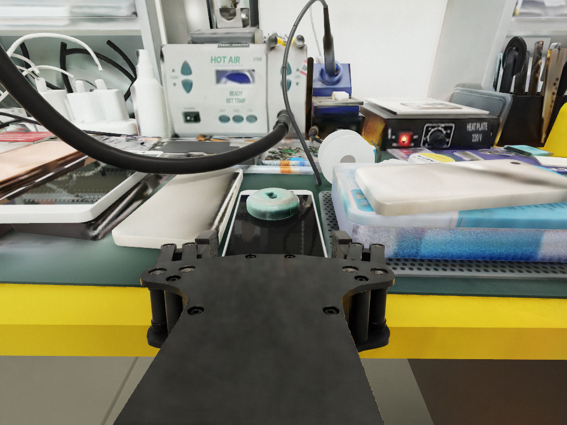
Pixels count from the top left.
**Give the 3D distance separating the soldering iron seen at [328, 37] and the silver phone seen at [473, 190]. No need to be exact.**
29 cm.

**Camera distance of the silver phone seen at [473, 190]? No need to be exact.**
18 cm.

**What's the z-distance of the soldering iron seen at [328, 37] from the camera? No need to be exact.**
37 cm.

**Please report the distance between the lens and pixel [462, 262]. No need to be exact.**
18 cm.

